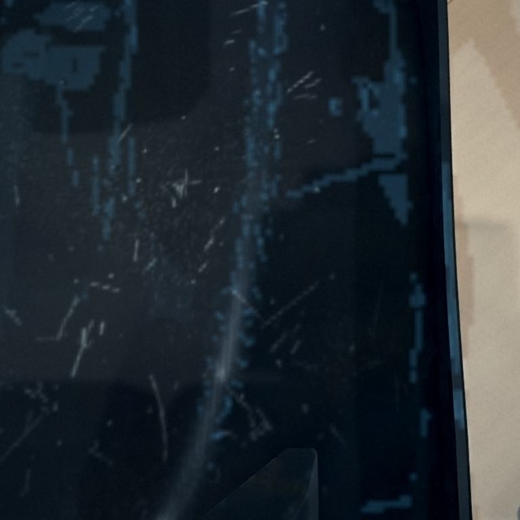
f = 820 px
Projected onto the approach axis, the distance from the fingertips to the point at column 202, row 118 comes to 7.9 cm.
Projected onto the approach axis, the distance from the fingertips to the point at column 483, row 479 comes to 27.5 cm.
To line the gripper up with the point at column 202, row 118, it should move 4.6 cm left and 4.1 cm up.
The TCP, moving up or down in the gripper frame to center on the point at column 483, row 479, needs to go 16.1 cm down.
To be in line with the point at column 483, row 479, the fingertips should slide 5.1 cm right.
